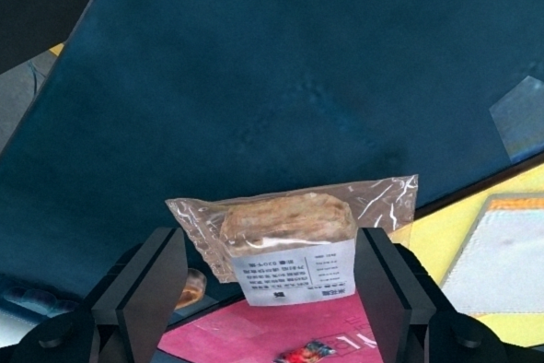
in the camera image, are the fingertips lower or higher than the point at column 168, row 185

lower

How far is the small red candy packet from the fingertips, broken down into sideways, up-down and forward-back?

right: 0.050m, down: 0.250m, forward: 0.175m

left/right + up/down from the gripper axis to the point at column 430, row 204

right: 0.102m, down: 0.026m

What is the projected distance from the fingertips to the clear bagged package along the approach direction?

0.061m

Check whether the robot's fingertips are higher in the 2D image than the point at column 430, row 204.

no

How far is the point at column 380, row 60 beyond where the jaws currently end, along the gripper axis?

0.066m

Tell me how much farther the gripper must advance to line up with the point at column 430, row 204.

0.094m

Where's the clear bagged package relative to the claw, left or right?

right

